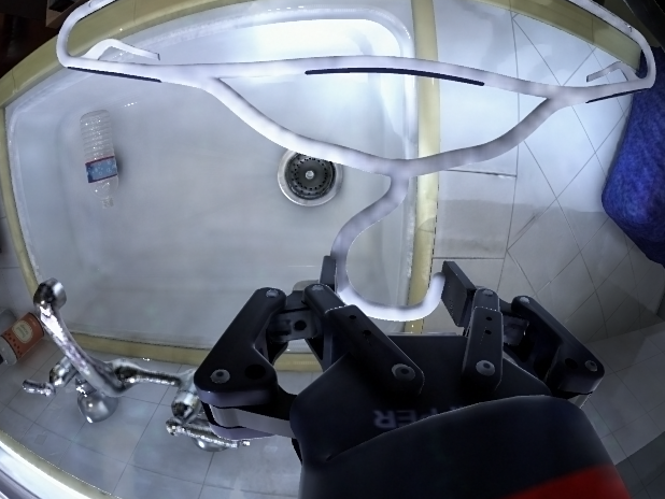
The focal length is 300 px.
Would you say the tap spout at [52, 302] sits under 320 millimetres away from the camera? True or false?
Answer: true
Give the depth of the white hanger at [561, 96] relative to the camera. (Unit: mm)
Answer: ~118 millimetres
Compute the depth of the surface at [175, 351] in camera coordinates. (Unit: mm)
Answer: ~421 millimetres
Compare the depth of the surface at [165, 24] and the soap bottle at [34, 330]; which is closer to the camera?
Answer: the surface at [165, 24]
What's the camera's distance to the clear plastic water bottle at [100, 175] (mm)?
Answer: ~417 millimetres
